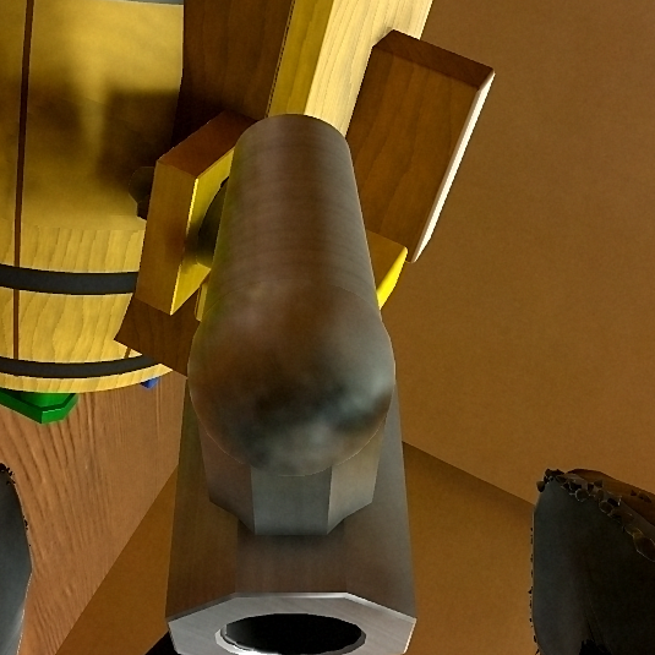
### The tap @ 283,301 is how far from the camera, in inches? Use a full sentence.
From the look of it, the tap @ 283,301 is 2.4 in from the camera.

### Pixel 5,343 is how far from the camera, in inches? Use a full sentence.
From the look of it, pixel 5,343 is 8.0 in from the camera.

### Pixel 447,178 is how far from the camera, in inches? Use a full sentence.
From the look of it, pixel 447,178 is 7.6 in from the camera.

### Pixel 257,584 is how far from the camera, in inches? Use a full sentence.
From the look of it, pixel 257,584 is 2.8 in from the camera.

